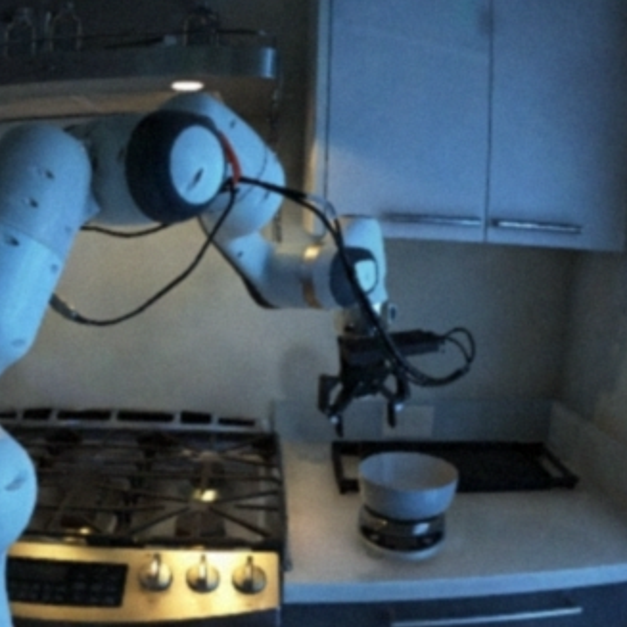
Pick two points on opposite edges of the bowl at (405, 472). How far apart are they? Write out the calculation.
Real size ≈ 16.3 cm
Edge pixels: (360, 486), (456, 486)
Size in pixels = 456 - 360 = 96 px
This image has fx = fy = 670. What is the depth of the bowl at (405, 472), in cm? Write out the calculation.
Distance from the camera = focal length * real size / size in pixels = 670 * 16.3 / 96 = 113.8 cm
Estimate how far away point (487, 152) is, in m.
1.158
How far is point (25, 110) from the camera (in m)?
1.232
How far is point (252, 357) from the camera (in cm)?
156.5
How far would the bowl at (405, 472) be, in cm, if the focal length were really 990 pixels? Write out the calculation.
Distance from the camera = focal length * real size / size in pixels = 990 * 16.3 / 96 = 168.1 cm
